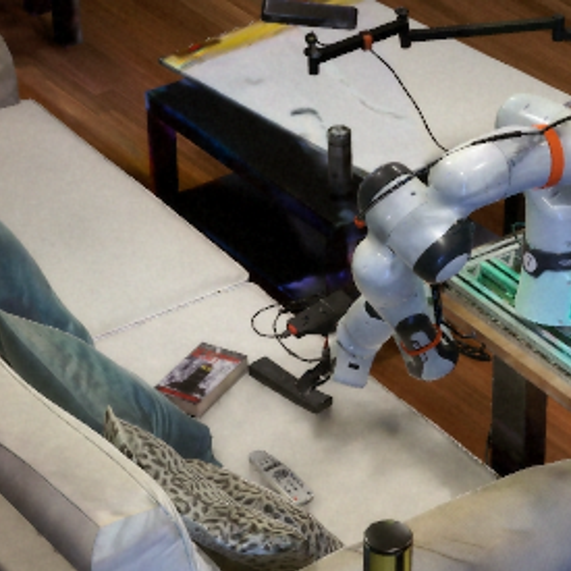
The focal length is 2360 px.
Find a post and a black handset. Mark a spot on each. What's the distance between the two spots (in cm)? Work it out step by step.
Post: at (378, 563), depth ≈ 322.7 cm
Black handset: at (324, 401), depth ≈ 439.2 cm
Difference in the image plane ≈ 22.8 cm
Depth difference = 439.2 - 322.7 = 116.5 cm
Total distance = √(difference in the image plane² + depth difference²) = √(22.8² + 116.5²) = 118.7 cm
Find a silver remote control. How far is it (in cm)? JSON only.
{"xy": [293, 486], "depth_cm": 420.2}
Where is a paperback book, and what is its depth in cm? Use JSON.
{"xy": [202, 362], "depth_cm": 448.7}
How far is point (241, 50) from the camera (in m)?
5.80
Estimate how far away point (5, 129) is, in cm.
530.8
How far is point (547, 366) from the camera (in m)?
4.12
